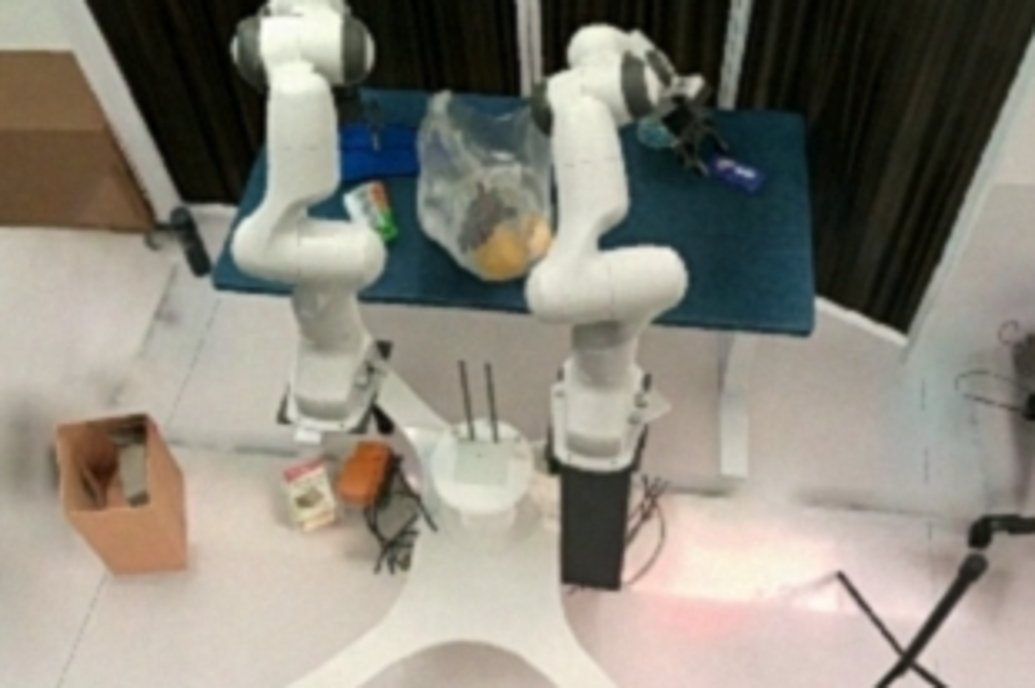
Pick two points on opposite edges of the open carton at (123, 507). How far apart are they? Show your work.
Physical span: about 38.0 cm
Edges: (115, 417), (130, 573)
Apparent span = sqrt((130 - 115)^2 + (573 - 417)^2) = 157 px
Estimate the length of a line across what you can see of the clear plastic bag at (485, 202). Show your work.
Physical span: about 32.5 cm
Edges: (485, 114), (485, 280)
Apparent span = 280 - 114 = 166 px
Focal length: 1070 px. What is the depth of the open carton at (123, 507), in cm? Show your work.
Depth = focal length * physical span / apparent span = 1070 * 38.0 / 157 = 259.0 cm
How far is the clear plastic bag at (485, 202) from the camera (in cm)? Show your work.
Depth = focal length * physical span / apparent span = 1070 * 32.5 / 166 = 209.5 cm
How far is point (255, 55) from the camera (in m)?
1.67
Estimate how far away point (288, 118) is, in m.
1.64
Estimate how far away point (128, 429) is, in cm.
247.6
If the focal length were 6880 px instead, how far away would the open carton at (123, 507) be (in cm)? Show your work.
Depth = focal length * physical span / apparent span = 6880 * 38.0 / 157 = 1665.2 cm
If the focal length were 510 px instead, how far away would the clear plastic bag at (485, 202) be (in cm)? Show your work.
Depth = focal length * physical span / apparent span = 510 * 32.5 / 166 = 99.8 cm
